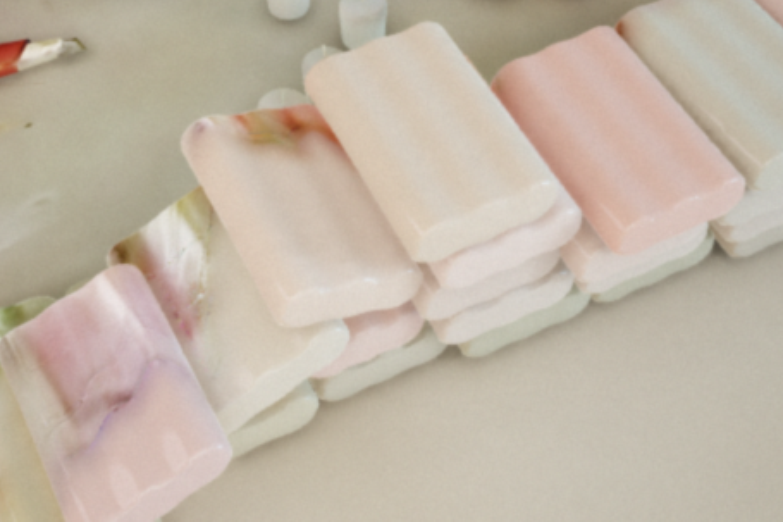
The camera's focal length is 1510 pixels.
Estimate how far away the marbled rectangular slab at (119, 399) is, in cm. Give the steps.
Physical span ≈ 10.4 cm
Edges: (34, 442), (189, 365)
Apparent span = √((189 - 34)² + (442 - 365)²) = 173 px
Distance from the camera = focal length · physical span / apparent span = 1510 · 10.4 / 173 = 90.8 cm
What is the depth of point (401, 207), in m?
0.888
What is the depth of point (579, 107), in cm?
97.9
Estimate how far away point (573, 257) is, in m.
0.948
